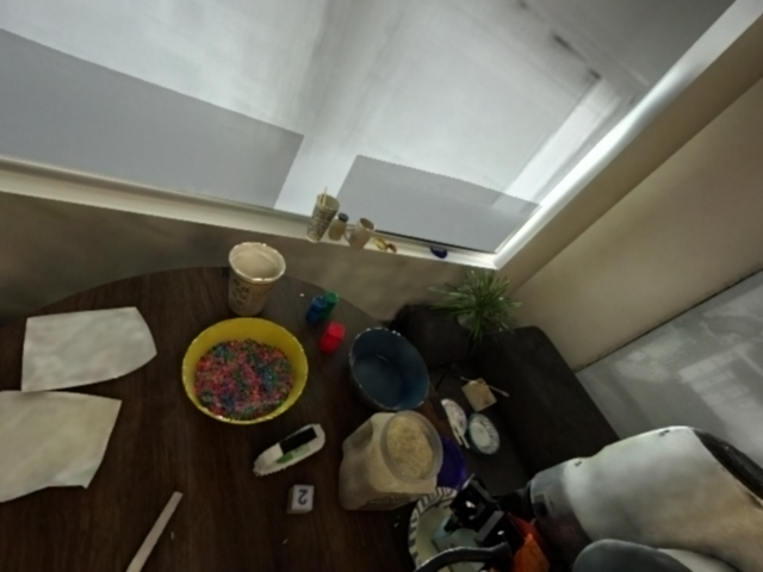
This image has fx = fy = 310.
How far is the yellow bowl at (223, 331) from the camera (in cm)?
49.3
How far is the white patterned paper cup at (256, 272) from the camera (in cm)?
59.8
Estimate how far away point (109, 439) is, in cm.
39.3
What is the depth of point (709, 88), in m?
1.192
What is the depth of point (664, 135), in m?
1.319
